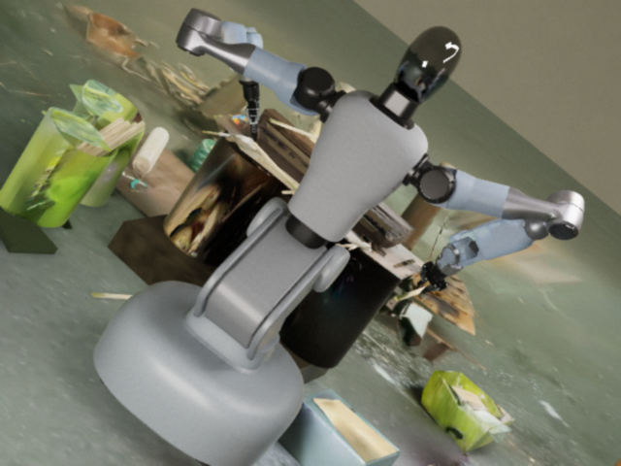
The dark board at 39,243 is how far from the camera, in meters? about 4.25 m
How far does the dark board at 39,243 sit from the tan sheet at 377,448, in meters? about 1.20 m
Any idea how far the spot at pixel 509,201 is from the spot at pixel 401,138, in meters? about 0.33 m
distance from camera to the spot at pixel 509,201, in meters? about 3.65 m
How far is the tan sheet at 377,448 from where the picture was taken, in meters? about 4.14 m
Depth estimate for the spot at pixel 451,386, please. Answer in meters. about 4.99 m
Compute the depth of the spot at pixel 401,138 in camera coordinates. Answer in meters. about 3.62 m
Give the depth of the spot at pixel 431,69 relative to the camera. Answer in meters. about 3.60 m
